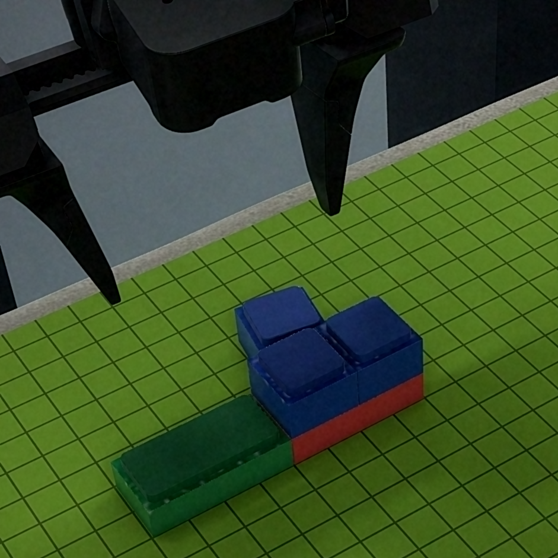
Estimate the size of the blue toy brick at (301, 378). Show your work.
Actual size ≈ 3.7 cm
Endpoints: (282, 339), (324, 422)
Size in pixels = √((324 − 282)² + (422 − 339)²) = 93 px
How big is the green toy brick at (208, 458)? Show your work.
Actual size ≈ 6.5 cm
Endpoints: (126, 501), (276, 423)
Size in pixels = √((276 − 126)² + (501 − 423)²) = 169 px
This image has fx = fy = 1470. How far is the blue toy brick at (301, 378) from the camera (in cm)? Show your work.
Distance from the camera = focal length × actual size ÷ size in pixels = 1470 × 3.7 ÷ 93 = 58.5 cm
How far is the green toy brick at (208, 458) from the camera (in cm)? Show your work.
Distance from the camera = focal length × actual size ÷ size in pixels = 1470 × 6.5 ÷ 169 = 56.5 cm
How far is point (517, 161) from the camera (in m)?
0.728
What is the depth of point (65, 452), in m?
0.599
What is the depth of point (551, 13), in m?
1.004
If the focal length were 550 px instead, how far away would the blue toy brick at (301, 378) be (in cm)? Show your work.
Distance from the camera = focal length × actual size ÷ size in pixels = 550 × 3.7 ÷ 93 = 21.9 cm
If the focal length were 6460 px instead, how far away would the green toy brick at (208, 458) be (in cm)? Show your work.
Distance from the camera = focal length × actual size ÷ size in pixels = 6460 × 6.5 ÷ 169 = 248.5 cm
